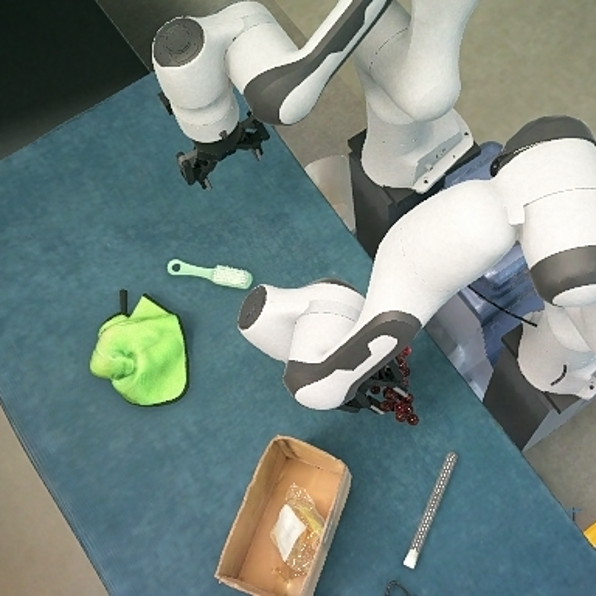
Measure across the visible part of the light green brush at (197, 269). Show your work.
True span ≈ 16.4 cm
Edges: (169, 263), (251, 281)
Span in the image = √((251 − 169)² + (281 − 263)²) = 84 px
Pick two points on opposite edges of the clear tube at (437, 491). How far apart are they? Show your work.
True span ≈ 19.0 cm
Edges: (412, 556), (453, 451)
Span in the image = √((453 − 412)² + (556 − 451)²) = 113 px
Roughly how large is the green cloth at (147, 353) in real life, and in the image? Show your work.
True span ≈ 18.7 cm
Edges: (101, 329), (189, 375)
Span in the image = √((189 − 101)² + (375 − 329)²) = 99 px
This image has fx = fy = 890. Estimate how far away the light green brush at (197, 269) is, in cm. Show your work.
Distance from the camera = focal length × true span / span in the image = 890 × 16.4 / 84 = 173.8 cm
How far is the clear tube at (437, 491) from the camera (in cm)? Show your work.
Distance from the camera = focal length × true span / span in the image = 890 × 19.0 / 113 = 149.6 cm
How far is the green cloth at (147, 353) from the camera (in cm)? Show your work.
Distance from the camera = focal length × true span / span in the image = 890 × 18.7 / 99 = 168.1 cm
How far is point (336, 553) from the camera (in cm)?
150.2
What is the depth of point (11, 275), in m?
1.701
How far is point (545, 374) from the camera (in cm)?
152.8
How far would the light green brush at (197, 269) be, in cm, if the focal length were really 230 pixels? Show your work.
Distance from the camera = focal length × true span / span in the image = 230 × 16.4 / 84 = 44.9 cm
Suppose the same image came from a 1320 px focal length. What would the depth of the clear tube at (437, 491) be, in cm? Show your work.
Distance from the camera = focal length × true span / span in the image = 1320 × 19.0 / 113 = 221.9 cm
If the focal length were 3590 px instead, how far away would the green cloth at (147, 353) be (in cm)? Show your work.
Distance from the camera = focal length × true span / span in the image = 3590 × 18.7 / 99 = 678.1 cm
